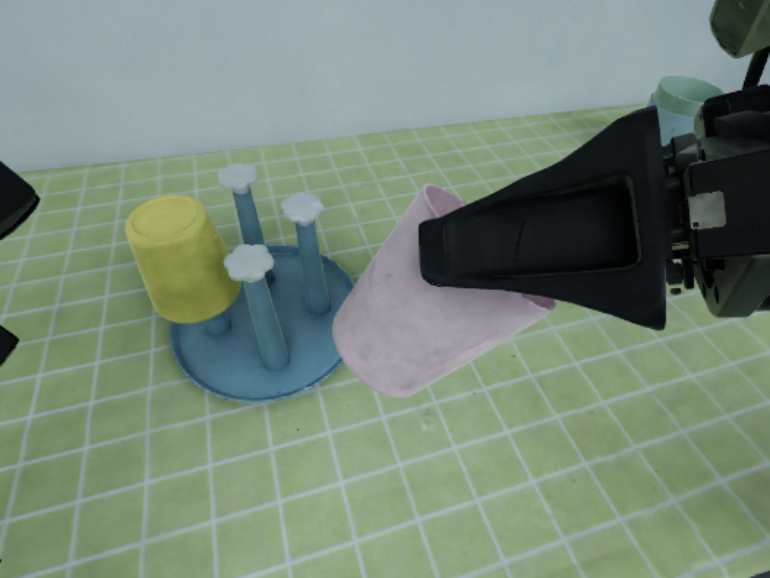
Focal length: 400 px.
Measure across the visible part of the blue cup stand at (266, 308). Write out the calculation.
True size ≈ 18.6 cm
Edge pixels: (237, 402), (304, 193)
Apparent size = sqrt((304 - 237)^2 + (402 - 193)^2) = 219 px
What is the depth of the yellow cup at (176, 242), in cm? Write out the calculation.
True size ≈ 10.3 cm
Edge pixels: (158, 196), (207, 320)
Apparent size = sqrt((207 - 158)^2 + (320 - 196)^2) = 133 px
Depth = focal length * true size / apparent size = 400 * 10.3 / 133 = 31.0 cm
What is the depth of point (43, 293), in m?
0.418
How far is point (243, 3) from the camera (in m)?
0.465
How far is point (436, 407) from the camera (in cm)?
34.7
